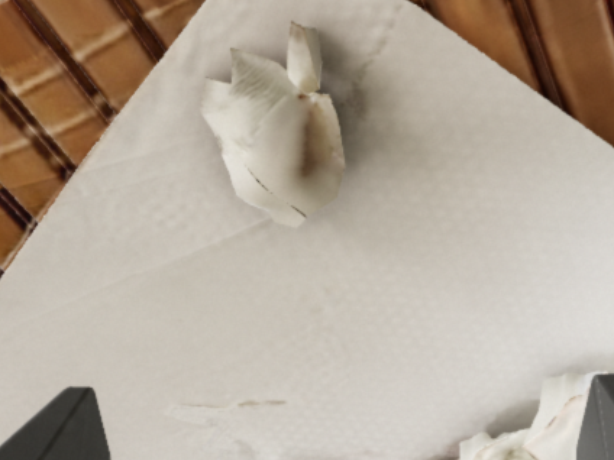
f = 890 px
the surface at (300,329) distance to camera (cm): 16.3
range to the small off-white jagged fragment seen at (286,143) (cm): 12.6
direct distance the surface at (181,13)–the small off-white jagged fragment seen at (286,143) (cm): 2.3
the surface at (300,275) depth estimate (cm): 15.5
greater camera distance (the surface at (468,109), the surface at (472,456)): surface at (472,456)
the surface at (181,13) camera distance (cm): 12.4
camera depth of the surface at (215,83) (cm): 12.7
